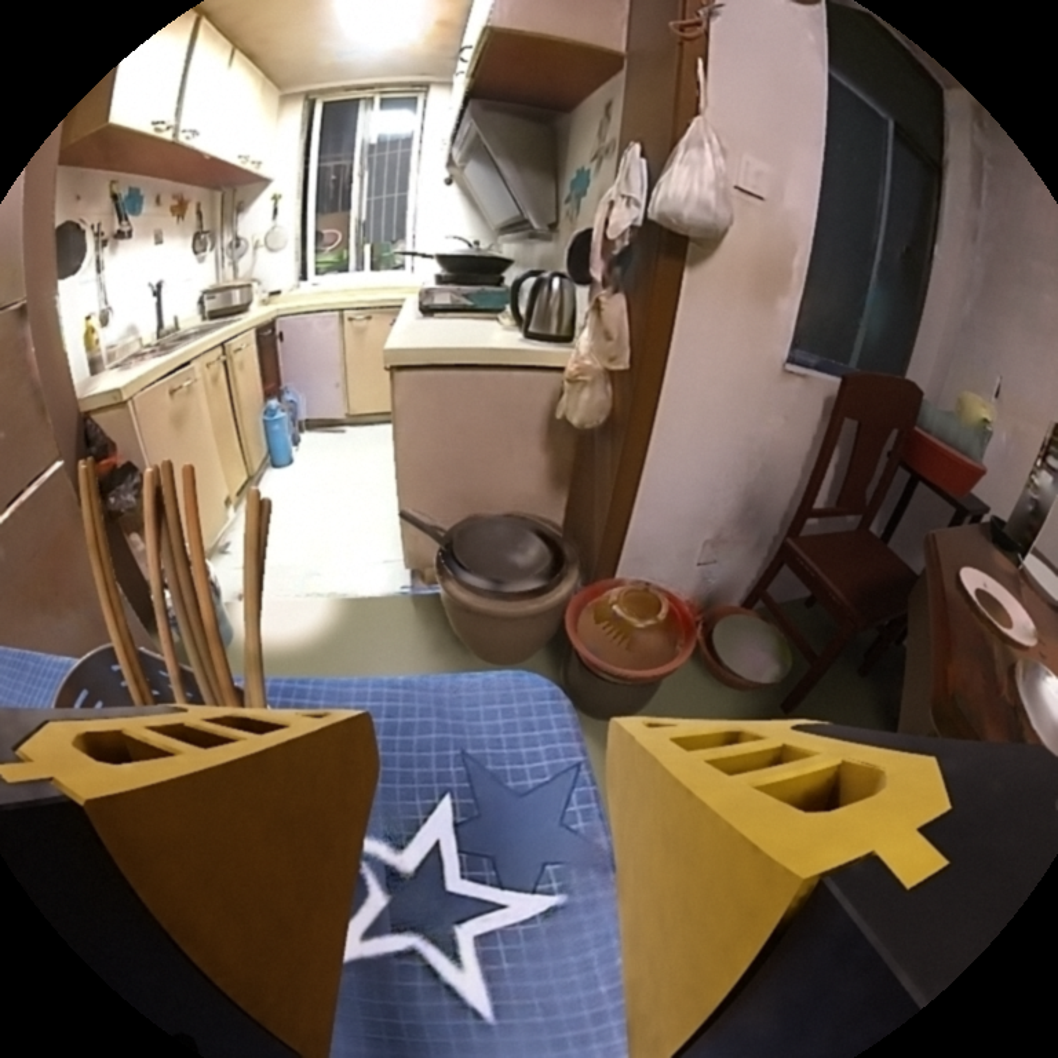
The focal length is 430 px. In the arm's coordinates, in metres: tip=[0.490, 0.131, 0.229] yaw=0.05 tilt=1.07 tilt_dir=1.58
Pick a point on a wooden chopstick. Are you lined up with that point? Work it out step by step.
Wooden chopstick: at (156, 564)
Going straight down, the gripper lands at: (489, 885)
Offset right in the picture ≈ -0.138 m
Offset up in the picture ≈ 0.058 m
Picture right, in the arm's axes = (cos(yaw), sin(yaw)) = (cos(0.05), sin(0.05)) = (0.999, 0.050)
Picture up, in the arm's axes = (-sin(yaw), cos(yaw)) = (-0.050, 0.999)
Move = offset right × picture right + offset up × picture up = -0.138 × (0.999, 0.050) + 0.058 × (-0.050, 0.999) = (-0.141, 0.051) m
Target = tip + move = (0.490, 0.131) + (-0.141, 0.051) = (0.349, 0.182) m
Length of the move = √((-0.141)² + 0.051²) = 0.150 m
Lined up (within 0.02 m)? 0.150 ≥ 0.02, so no
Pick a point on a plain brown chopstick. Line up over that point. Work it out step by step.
Plain brown chopstick: at (113, 582)
Going straight down, the gripper lands at: (489, 885)
Offset right in the picture ≈ -0.185 m
Offset up in the picture ≈ 0.058 m
Picture right, in the arm's axes = (cos(yaw), sin(yaw)) = (cos(0.05), sin(0.05)) = (0.999, 0.050)
Picture up, in the arm's axes = (-sin(yaw), cos(yaw)) = (-0.050, 0.999)
Move = offset right × picture right + offset up × picture up = -0.185 × (0.999, 0.050) + 0.058 × (-0.050, 0.999) = (-0.188, 0.049) m
Target = tip + move = (0.490, 0.131) + (-0.188, 0.049) = (0.302, 0.180) m
Length of the move = √((-0.188)² + 0.049²) = 0.194 m
Lined up before the move (within 0.02 m)? 0.194 ≥ 0.02, so no
